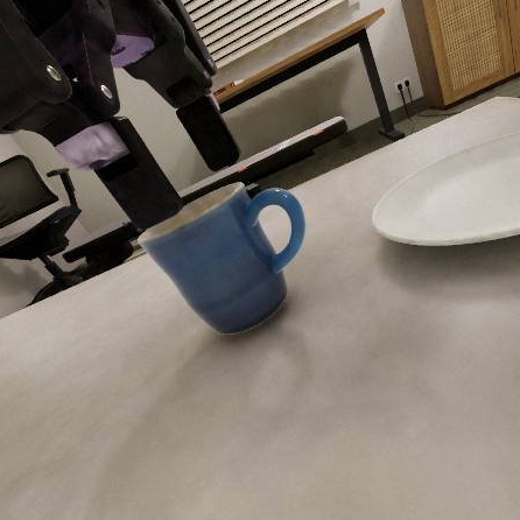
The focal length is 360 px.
**Would you mind estimating how wide the blue cup at pixel [229, 254] is (mm)? Reply in plain English.**
79 millimeters or so.

**At what distance from the camera does the blue cup at pixel [229, 254] appear (mm)? Reply in plain English.**
Maybe 177 millimeters.

